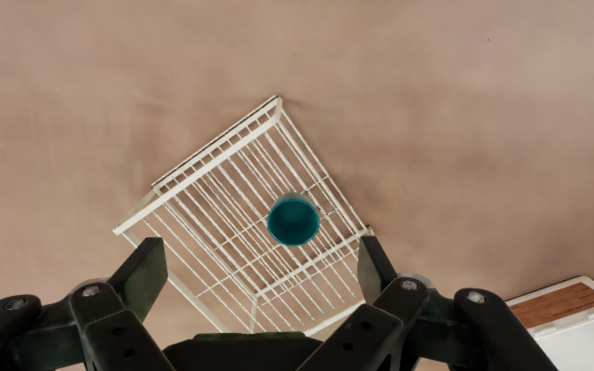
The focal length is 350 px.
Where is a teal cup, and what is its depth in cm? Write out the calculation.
Pixel: (294, 218)
Edges: (282, 243), (306, 196)
Size in the image = sqrt((306 - 282)^2 + (243 - 196)^2) = 53 px
True size ≈ 6.6 cm
Distance from the camera = focal length * true size / size in the image = 350 * 6.6 / 53 = 43.6 cm
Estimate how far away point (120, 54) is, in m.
0.54
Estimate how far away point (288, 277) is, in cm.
68.1
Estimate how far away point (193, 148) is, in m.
0.59
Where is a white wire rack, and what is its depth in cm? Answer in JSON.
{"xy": [250, 137], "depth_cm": 40.9}
